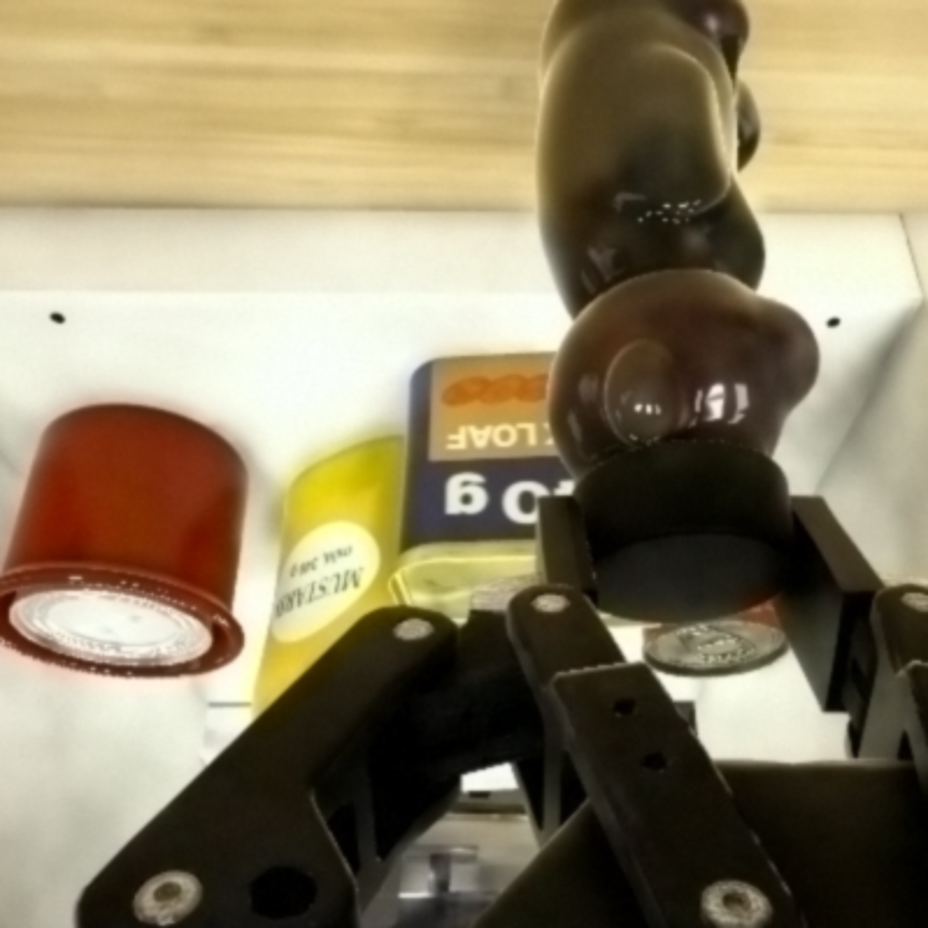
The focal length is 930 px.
Q1. How far across, left or right, is the red mug seen at 156,517 from the jaws?
A1. left 152 mm

Q2. how much do we translate the arm in the plane at right angles to the fingers to target the dark brown bottle seen at 668,245
A2. left 1 mm; up 49 mm

Q3. How far is the dark brown bottle seen at 668,245 in front of your fingers, counting only the gripper's forward direction?
A3. 24 mm

